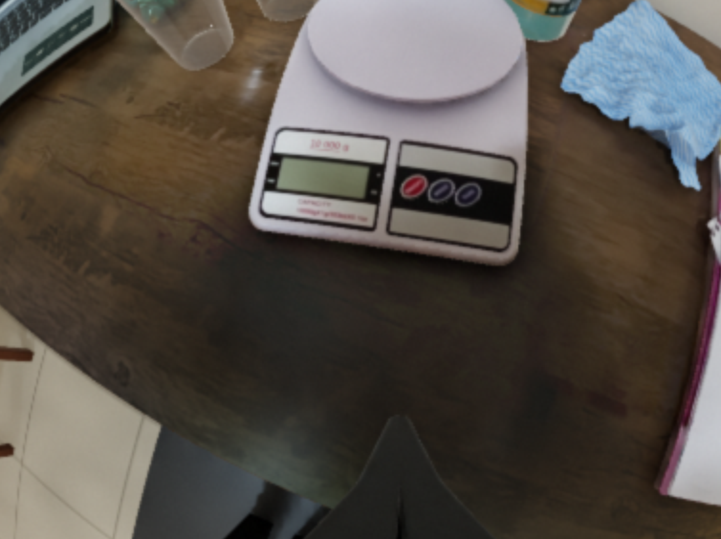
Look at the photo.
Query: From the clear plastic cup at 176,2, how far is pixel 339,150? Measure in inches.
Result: 5.8
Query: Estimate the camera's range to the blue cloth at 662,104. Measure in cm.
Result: 21.1
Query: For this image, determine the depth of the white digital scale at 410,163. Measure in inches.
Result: 8.9
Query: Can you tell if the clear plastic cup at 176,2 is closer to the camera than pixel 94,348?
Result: yes
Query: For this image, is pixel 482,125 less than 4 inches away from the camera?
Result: no
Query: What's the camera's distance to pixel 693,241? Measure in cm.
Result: 22.0
